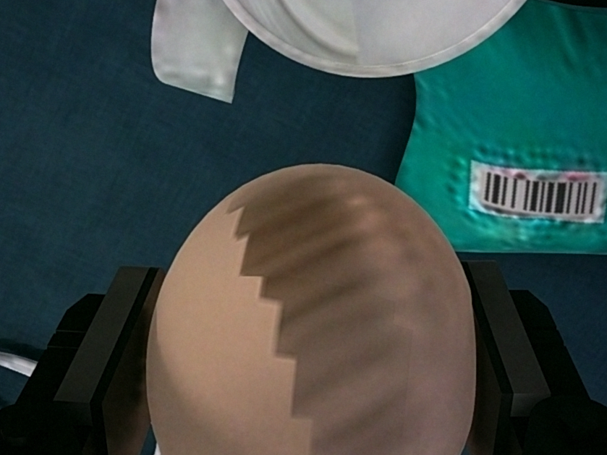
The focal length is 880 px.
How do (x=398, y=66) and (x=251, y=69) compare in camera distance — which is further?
(x=251, y=69)

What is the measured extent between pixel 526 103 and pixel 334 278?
0.17 metres

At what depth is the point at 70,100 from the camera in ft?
1.00

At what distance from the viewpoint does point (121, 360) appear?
12.5 cm

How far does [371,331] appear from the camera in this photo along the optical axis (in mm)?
118

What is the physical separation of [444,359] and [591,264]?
230 millimetres

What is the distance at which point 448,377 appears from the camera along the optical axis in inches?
4.93

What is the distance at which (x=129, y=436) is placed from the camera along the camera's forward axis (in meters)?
0.13

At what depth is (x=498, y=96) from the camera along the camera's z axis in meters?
0.27

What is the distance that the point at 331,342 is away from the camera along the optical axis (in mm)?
116

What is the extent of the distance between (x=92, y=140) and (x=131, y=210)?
3.0cm

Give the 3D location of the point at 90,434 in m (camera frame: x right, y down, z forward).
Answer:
(-0.028, 0.028, 0.117)

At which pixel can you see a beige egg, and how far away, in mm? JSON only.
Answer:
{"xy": [283, 389], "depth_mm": 116}

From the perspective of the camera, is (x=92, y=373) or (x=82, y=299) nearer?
(x=92, y=373)

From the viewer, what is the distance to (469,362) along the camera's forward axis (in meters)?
0.13

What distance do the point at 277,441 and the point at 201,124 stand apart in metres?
0.21

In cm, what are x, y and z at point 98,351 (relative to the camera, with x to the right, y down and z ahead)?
(-2.9, 1.8, 12.6)
